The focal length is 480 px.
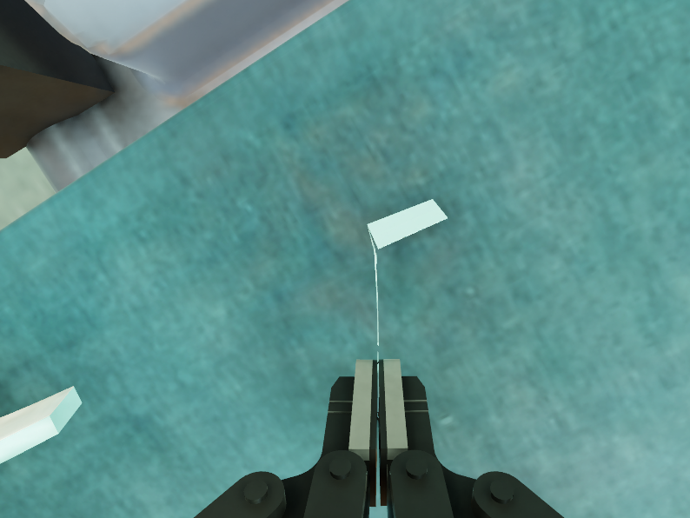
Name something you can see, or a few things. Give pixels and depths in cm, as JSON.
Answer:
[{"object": "pale bent strip", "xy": [405, 226], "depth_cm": 13.8}]

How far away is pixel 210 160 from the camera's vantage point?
0.566 ft

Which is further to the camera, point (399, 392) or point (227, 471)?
point (227, 471)

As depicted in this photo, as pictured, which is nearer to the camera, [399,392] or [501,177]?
[399,392]

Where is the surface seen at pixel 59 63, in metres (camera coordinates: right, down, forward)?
(-0.244, -0.167, 0.440)

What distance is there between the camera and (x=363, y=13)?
159 mm

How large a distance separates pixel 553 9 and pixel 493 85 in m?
0.03

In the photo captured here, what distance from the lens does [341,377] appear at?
5.64 inches

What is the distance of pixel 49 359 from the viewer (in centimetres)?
19.3

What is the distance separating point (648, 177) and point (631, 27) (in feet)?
0.16

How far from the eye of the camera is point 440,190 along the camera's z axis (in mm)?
169

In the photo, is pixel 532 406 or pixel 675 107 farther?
pixel 532 406

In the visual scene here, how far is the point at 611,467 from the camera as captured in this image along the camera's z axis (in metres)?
0.19

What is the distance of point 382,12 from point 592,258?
0.367 feet

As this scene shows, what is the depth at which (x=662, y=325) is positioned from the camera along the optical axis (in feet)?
0.57

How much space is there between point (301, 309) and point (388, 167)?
6.2 cm

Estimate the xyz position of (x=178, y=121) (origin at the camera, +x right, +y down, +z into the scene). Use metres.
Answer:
(-0.056, -0.047, 0.171)

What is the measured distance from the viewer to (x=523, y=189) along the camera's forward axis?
16.7 centimetres
